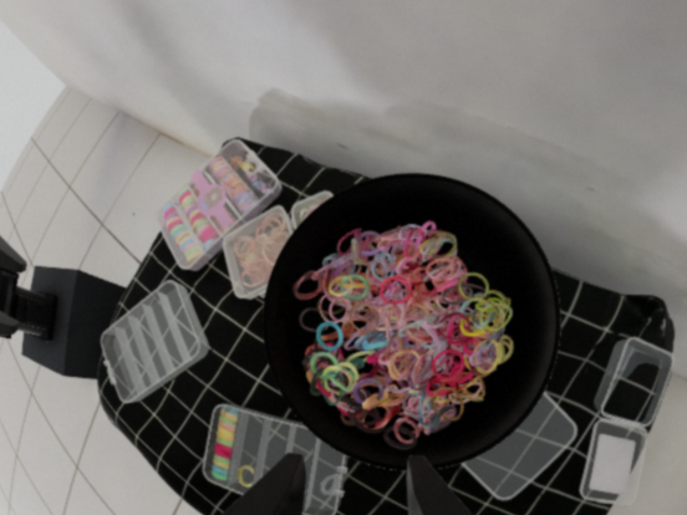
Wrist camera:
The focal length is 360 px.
### Which sits closer to the camera, the filled compartment box at (242, 197) or point (294, 382), in this frame?
point (294, 382)

### Which of these two is further from the camera: the small clear hinged box at (619, 462), the clear compartment box at (137, 337)?
clear compartment box

### Estimate the distance between the camera and point (350, 438). Give it in centimeters. Just the number.
20.6

### How far into the scene is point (107, 402), counting from the camera in centimeters? Just the number.
30.7

### Depth-wise, point (620, 397) or point (381, 509): which comes first?
point (620, 397)

### How far does the camera sit from point (467, 200) in centimeters? Just the number.
21.8

### How far does the camera sit from point (599, 350) in centimeters? Just the number.
21.8

